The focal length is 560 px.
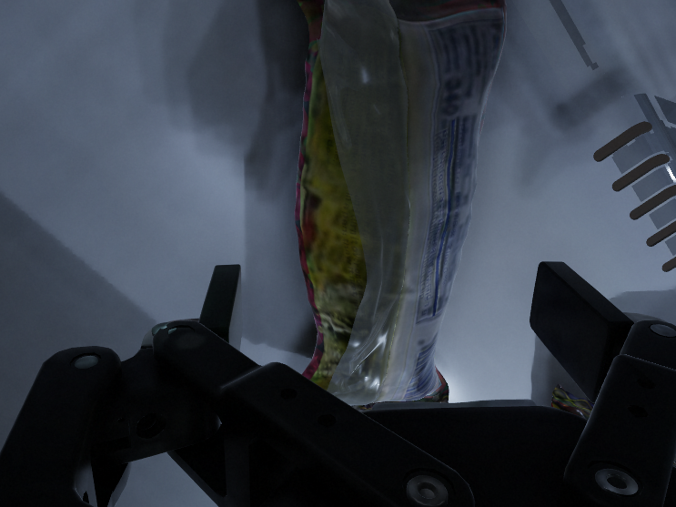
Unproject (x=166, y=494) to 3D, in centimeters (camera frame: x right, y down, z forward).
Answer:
(-8.2, 11.4, 27.3)

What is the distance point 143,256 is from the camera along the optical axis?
8.13 inches

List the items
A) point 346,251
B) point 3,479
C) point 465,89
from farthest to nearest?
point 346,251 → point 465,89 → point 3,479

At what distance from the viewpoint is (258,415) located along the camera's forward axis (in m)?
0.090

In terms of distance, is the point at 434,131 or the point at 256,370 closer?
the point at 256,370

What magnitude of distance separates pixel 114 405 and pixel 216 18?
4.71 inches

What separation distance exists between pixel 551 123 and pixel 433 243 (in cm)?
6.9

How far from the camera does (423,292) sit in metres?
0.185

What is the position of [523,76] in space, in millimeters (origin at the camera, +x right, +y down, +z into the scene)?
(64, -61, 192)

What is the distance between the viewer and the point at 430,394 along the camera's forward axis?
0.233 metres

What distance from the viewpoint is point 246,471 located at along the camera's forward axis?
9.7cm

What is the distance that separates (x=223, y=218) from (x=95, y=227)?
0.150ft

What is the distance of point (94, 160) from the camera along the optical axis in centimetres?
18.6

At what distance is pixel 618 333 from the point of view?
13.2cm

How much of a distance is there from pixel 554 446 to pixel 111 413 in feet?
0.256

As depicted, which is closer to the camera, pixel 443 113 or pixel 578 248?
pixel 443 113

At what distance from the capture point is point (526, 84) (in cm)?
19.3
